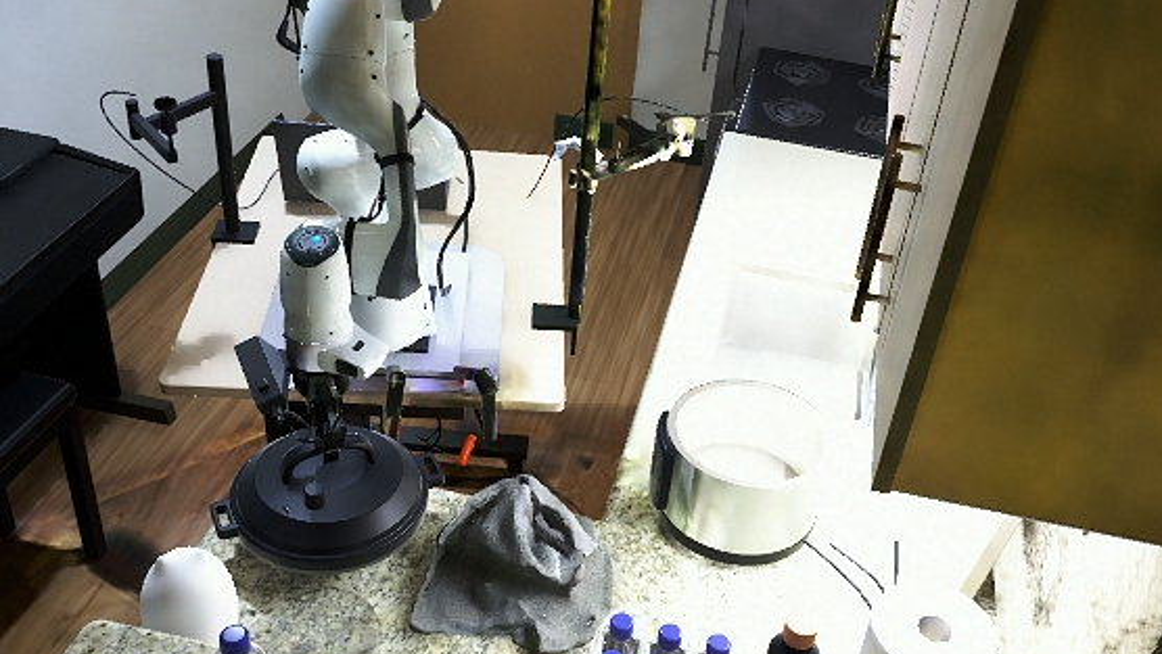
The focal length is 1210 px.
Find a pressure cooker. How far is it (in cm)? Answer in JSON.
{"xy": [703, 477], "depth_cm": 176.8}
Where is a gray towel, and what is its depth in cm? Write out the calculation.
Position in the image: (521, 586)
Opposite edges: (436, 544), (611, 590)
Size in the image = √((611 - 436)² + (590 - 544)²) = 181 px
True size ≈ 26.7 cm
Depth = focal length × true size / size in the image = 1210 × 26.7 / 181 = 178.5 cm
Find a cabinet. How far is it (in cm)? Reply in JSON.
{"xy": [977, 141], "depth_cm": 92.2}
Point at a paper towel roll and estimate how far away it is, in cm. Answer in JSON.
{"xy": [956, 642], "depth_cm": 140.2}
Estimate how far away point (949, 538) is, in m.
1.923
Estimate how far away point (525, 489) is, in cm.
178.2
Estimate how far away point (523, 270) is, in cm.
237.6
